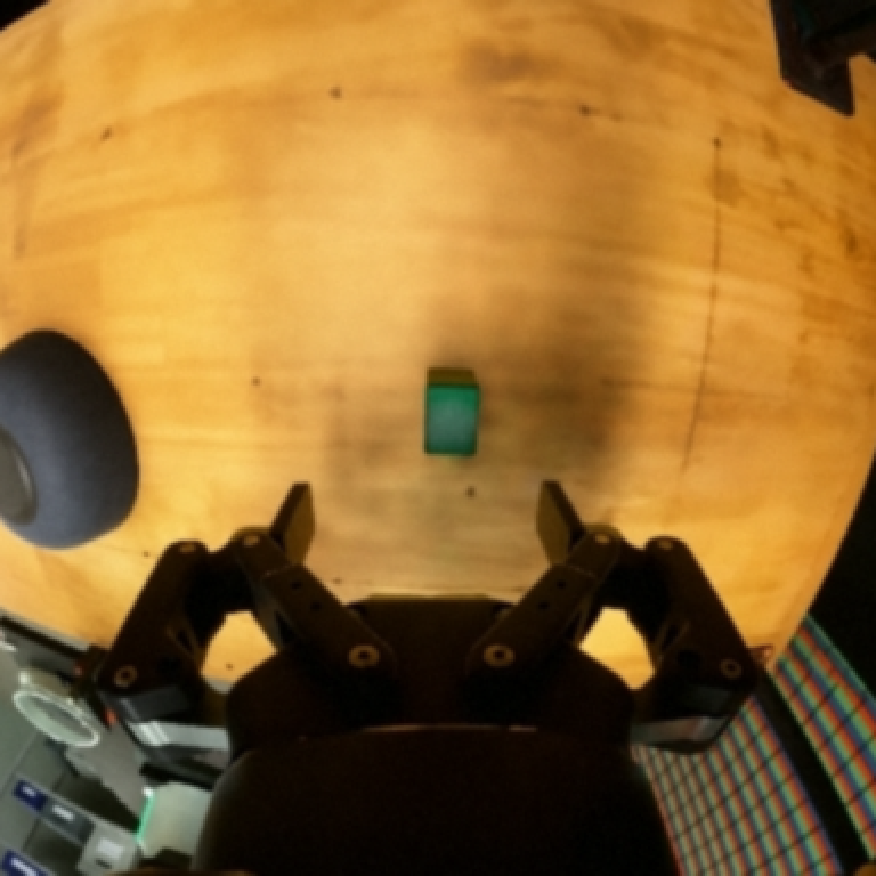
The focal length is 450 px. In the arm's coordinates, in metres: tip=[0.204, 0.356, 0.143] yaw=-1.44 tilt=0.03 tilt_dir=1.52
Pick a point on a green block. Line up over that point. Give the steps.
Green block: at (452, 432)
Where the gripper would land: (427, 446)
Offset right in the image ≈ 0.012 m
Offset up in the image ≈ 0.007 m
Image right, in the arm's axes = (cos(yaw), sin(yaw)) = (cos(-1.44), sin(-1.44)) = (0.130, -0.991)
Image up, in the arm's axes = (-sin(yaw), cos(yaw)) = (0.991, 0.130)
Move = offset right × image right + offset up × image up = 0.012 × (0.130, -0.991) + 0.007 × (0.991, 0.130) = (0.008, -0.011) m
New position = tip + move = (0.204, 0.356) + (0.008, -0.011) = (0.212, 0.345) m
Distance to move = √(0.008² + (-0.011)²) = 0.014 m
Lined up already (within 0.02 m)? 0.014 < 0.02, so yes
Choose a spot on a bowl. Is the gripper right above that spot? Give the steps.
Bowl: at (53, 404)
Where the gripper would land: (427, 446)
Offset right in the image ≈ -0.226 m
Offset up in the image ≈ 0.026 m
Image right, in the arm's axes = (cos(yaw), sin(yaw)) = (cos(-1.44), sin(-1.44)) = (0.130, -0.991)
Image up, in the arm's axes = (-sin(yaw), cos(yaw)) = (0.991, 0.130)
Move = offset right × image right + offset up × image up = -0.226 × (0.130, -0.991) + 0.026 × (0.991, 0.130) = (-0.004, 0.227) m
New position = tip + move = (0.204, 0.356) + (-0.004, 0.227) = (0.200, 0.583) m
Distance to move = √((-0.004)² + 0.227²) = 0.227 m
Lined up (within 0.02 m)? 0.227 ≥ 0.02, so no
